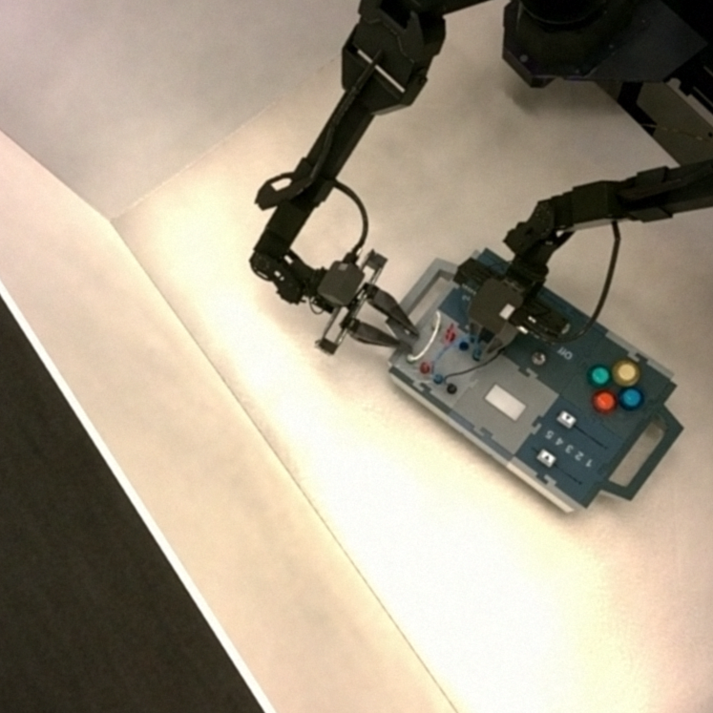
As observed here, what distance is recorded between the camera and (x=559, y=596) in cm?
102.3

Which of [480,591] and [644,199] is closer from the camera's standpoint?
[644,199]

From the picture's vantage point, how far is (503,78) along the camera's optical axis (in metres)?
1.213

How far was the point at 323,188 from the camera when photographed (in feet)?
3.056

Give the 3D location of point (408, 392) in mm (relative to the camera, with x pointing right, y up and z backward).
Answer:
(74, -52, -1102)

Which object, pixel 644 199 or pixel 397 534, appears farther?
pixel 397 534

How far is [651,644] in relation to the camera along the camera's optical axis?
0.993 metres

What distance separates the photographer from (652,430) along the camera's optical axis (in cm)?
105.5

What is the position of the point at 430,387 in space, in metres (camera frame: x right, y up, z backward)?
(0.100, -0.042, -1.025)

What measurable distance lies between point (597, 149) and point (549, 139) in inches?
2.93

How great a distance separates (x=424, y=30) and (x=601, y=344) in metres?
0.460

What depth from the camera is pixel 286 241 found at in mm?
972

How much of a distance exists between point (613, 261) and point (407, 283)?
0.396m

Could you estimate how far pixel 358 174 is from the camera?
3.972 feet

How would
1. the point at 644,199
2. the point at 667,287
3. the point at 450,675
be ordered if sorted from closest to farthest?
the point at 644,199 → the point at 450,675 → the point at 667,287

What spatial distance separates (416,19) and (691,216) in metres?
0.560

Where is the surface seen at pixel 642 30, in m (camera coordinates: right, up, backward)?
(0.406, 0.463, -1.081)

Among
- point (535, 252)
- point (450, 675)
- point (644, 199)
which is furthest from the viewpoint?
point (450, 675)

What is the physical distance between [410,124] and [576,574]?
28.36 inches

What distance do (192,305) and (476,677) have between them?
0.681 meters

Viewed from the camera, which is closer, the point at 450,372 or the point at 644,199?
the point at 644,199

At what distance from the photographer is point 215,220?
122.8 centimetres

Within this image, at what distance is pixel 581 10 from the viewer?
100.0 cm
